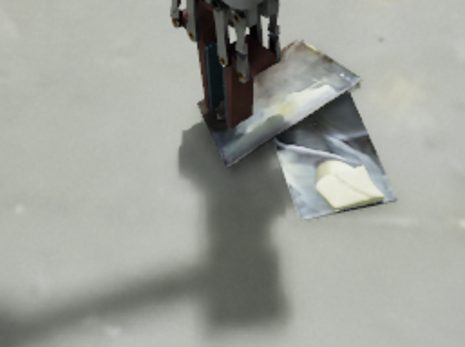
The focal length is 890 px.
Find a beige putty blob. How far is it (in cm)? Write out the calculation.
Location: (337, 197)
Edges: (320, 195), (372, 183)
Size in pixels = sqrt((372 - 320)**2 + (195 - 183)**2) = 53 px
Actual size ~ 3.9 cm
Distance from the camera = focal length * actual size / size in pixels = 890 * 3.9 / 53 = 65.5 cm
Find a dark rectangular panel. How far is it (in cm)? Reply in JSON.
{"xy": [303, 156], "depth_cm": 66.0}
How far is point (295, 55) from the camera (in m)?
0.720
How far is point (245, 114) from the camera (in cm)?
64.6
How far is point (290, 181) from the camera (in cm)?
64.4
